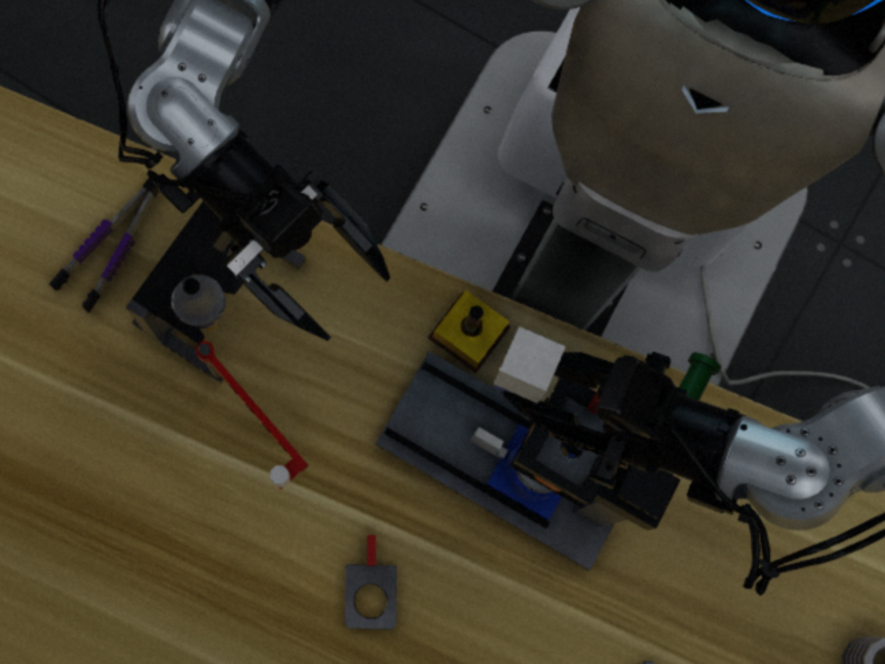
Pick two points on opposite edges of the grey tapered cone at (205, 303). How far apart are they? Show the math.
Real span ~ 4.6 cm
Endpoints: (175, 289), (224, 313)
Span in pixels = sqrt((224 - 175)**2 + (313 - 289)**2) = 55 px
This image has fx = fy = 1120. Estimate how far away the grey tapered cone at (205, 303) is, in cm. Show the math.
Distance from the camera = focal length * real span / span in pixels = 1120 * 4.6 / 55 = 93.7 cm
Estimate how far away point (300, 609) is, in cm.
96.1
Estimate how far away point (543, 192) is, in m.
1.626
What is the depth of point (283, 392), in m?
1.013
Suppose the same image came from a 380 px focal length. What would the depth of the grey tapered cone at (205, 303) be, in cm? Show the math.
Distance from the camera = focal length * real span / span in pixels = 380 * 4.6 / 55 = 31.8 cm
